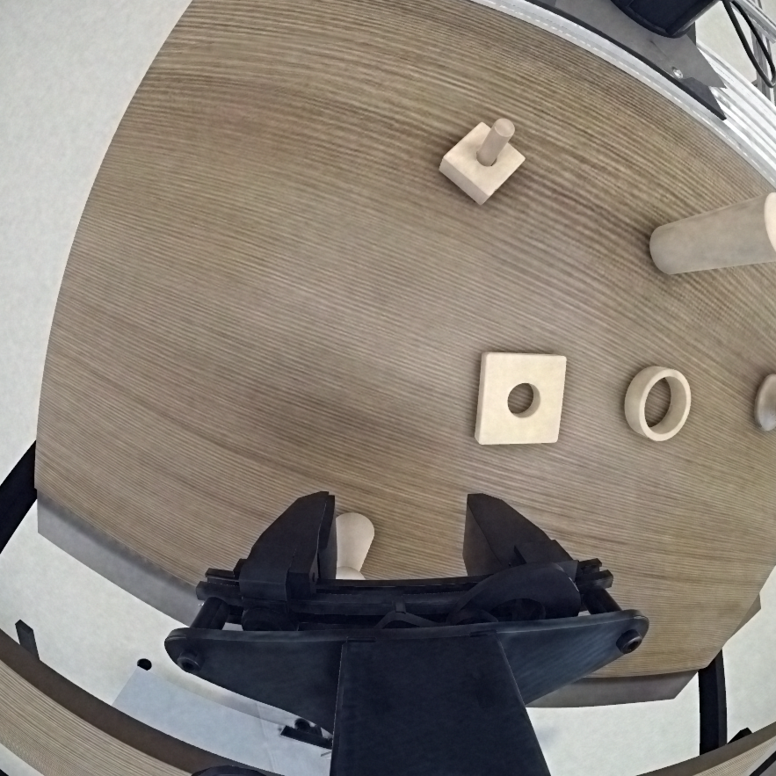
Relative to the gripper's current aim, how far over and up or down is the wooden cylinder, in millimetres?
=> 151 mm right, 104 mm up
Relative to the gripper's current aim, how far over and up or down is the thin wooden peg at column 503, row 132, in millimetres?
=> 43 mm right, 143 mm up
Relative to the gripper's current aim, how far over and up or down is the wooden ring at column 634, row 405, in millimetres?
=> 133 mm right, 23 mm up
